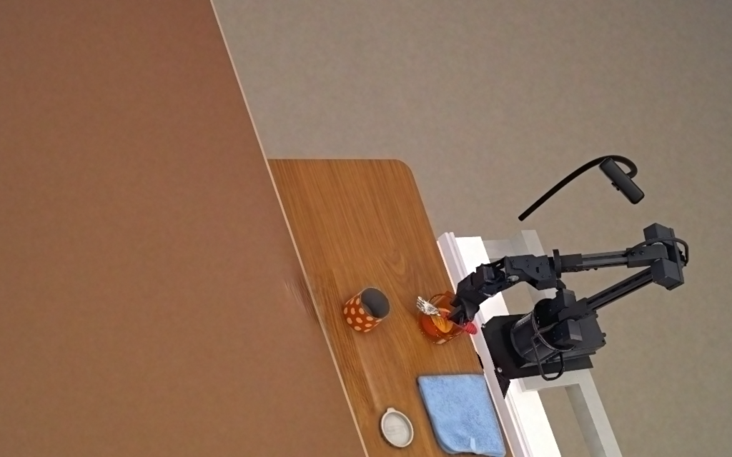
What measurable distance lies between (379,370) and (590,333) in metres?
0.461

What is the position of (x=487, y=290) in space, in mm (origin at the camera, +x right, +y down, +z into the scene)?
(206, 104, 2387)

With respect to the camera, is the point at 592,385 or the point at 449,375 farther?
the point at 592,385

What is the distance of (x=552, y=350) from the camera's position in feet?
8.453

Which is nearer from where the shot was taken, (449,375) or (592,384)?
(449,375)

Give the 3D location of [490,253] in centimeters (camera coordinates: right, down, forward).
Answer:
(24.6, 5.0, 279.3)

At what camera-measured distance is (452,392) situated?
8.164 ft

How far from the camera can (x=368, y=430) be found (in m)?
2.368

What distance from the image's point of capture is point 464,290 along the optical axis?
2.421 meters

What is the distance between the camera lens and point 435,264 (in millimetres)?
2635

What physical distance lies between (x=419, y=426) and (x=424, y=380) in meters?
0.085

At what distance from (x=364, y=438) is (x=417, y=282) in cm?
35.4

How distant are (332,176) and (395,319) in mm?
293

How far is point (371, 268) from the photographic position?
2544 mm

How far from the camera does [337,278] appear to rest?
2490mm

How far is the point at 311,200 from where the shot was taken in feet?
8.345

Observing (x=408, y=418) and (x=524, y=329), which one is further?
(x=524, y=329)

